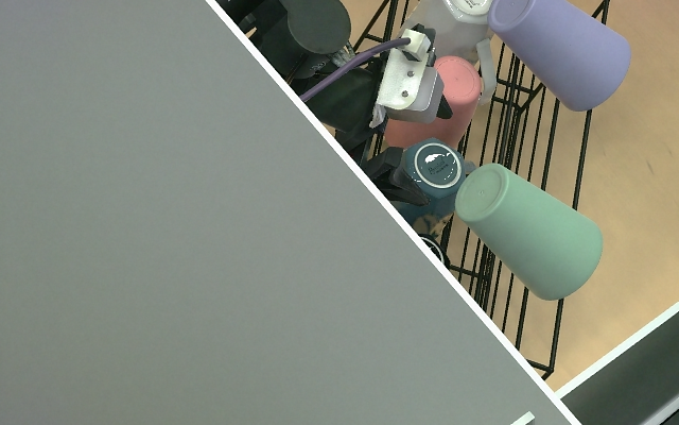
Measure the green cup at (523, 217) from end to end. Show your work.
True size ≈ 14.7 cm
Edges: (475, 169), (586, 280)
Size in the image = √((586 − 475)² + (280 − 169)²) = 157 px
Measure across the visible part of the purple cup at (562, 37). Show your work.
True size ≈ 7.6 cm
Edges: (530, 70), (586, 13)
Size in the image = √((586 − 530)² + (70 − 13)²) = 80 px
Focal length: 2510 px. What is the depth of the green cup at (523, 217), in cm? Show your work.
Distance from the camera = focal length × true size / size in the image = 2510 × 14.7 / 157 = 235.0 cm
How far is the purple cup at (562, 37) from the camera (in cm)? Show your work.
Distance from the camera = focal length × true size / size in the image = 2510 × 7.6 / 80 = 238.4 cm
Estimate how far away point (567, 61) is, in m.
2.384
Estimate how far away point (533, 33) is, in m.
2.362
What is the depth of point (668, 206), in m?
2.711
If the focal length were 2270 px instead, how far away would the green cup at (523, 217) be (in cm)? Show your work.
Distance from the camera = focal length × true size / size in the image = 2270 × 14.7 / 157 = 212.5 cm
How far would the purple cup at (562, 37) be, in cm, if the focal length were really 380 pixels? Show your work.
Distance from the camera = focal length × true size / size in the image = 380 × 7.6 / 80 = 36.1 cm
